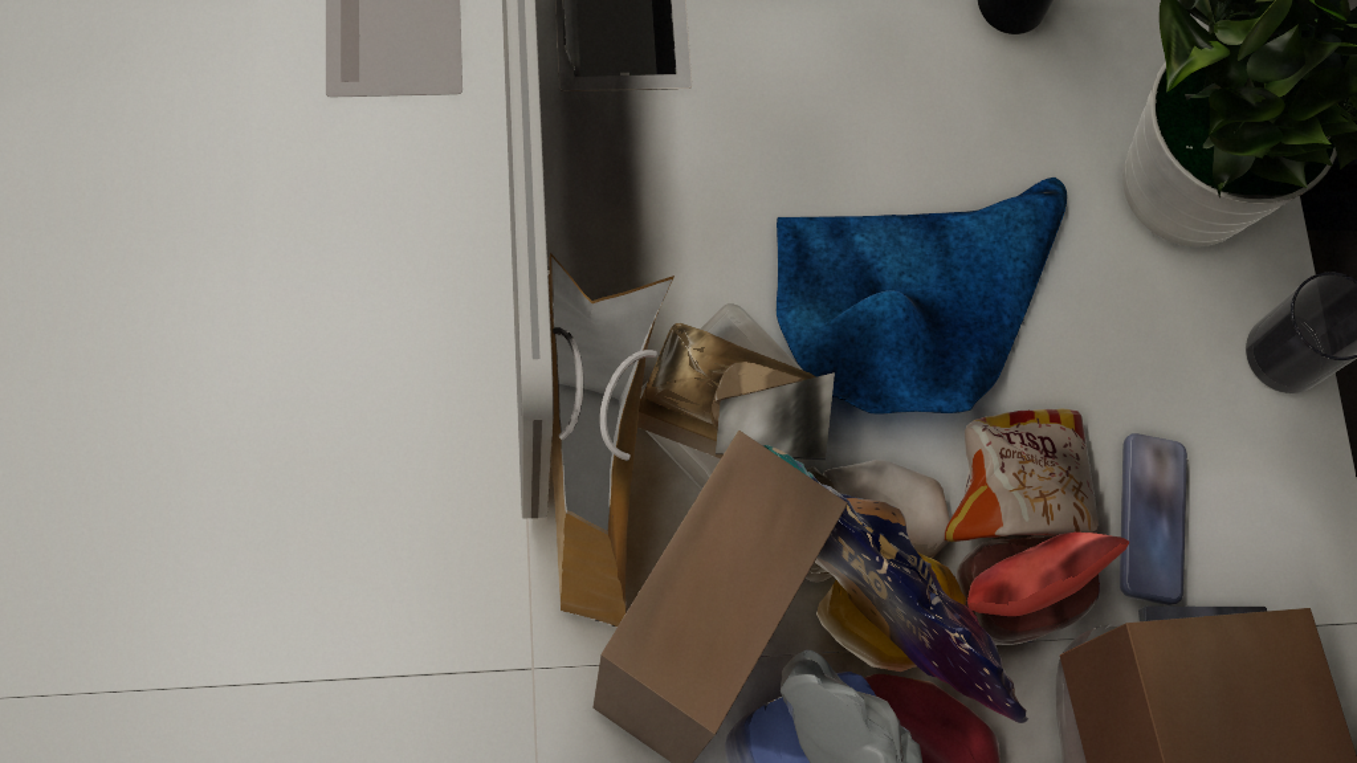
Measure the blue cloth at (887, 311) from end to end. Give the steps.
Real size: about 22.5 cm
Edges: (780, 328), (1034, 290)
Size in pixels = sqrt((1034 - 780)^2 + (328 - 290)^2) = 257 px
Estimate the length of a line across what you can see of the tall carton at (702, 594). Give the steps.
Real size: about 8.8 cm
Edges: (655, 565), (770, 636)
Size in pixels = sqrt((770 - 655)^2 + (636 - 565)^2) = 135 px
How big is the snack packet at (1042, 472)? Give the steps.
Real size: about 9.9 cm
Edges: (966, 477), (1090, 469)
Size in pixels = sqrt((1090 - 966)^2 + (477 - 469)^2) = 124 px
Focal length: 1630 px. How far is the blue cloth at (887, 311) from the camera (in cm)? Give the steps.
Distance from the camera = focal length * real size / size in pixels = 1630 * 22.5 / 257 = 142.7 cm
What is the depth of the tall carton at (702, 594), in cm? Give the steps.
Distance from the camera = focal length * real size / size in pixels = 1630 * 8.8 / 135 = 106.3 cm
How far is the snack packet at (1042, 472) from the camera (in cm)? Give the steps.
Distance from the camera = focal length * real size / size in pixels = 1630 * 9.9 / 124 = 130.1 cm
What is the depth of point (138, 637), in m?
1.267
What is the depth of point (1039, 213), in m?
1.411
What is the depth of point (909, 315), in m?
1.365
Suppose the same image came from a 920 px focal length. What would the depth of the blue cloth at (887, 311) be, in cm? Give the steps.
Distance from the camera = focal length * real size / size in pixels = 920 * 22.5 / 257 = 80.5 cm
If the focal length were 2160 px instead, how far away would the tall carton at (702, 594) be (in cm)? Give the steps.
Distance from the camera = focal length * real size / size in pixels = 2160 * 8.8 / 135 = 140.8 cm
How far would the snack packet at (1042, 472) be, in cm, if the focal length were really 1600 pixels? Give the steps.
Distance from the camera = focal length * real size / size in pixels = 1600 * 9.9 / 124 = 127.7 cm
